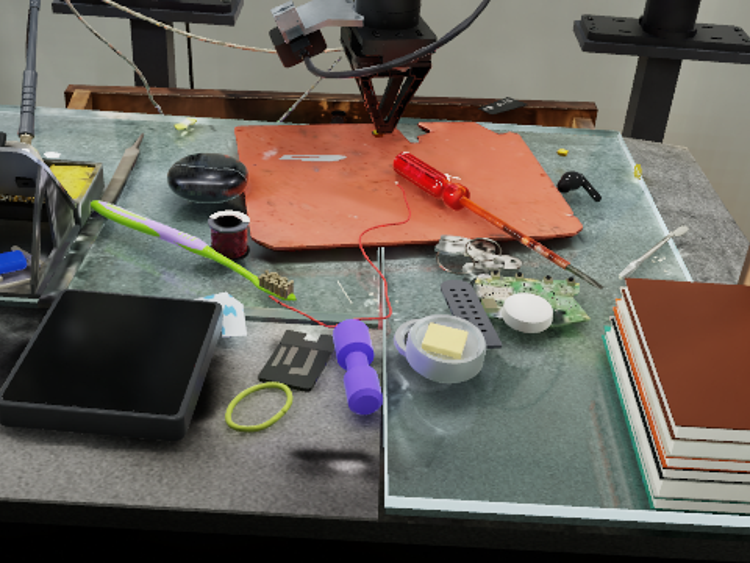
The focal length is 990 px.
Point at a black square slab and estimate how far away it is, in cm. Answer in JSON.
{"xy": [171, 340], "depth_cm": 64.2}
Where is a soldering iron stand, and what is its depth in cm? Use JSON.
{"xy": [22, 211], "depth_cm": 73.2}
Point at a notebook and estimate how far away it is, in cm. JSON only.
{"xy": [660, 487], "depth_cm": 54.9}
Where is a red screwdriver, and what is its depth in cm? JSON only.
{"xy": [430, 174], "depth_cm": 82.7}
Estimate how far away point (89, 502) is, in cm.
54.6
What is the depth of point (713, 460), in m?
0.54
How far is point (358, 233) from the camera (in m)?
0.78
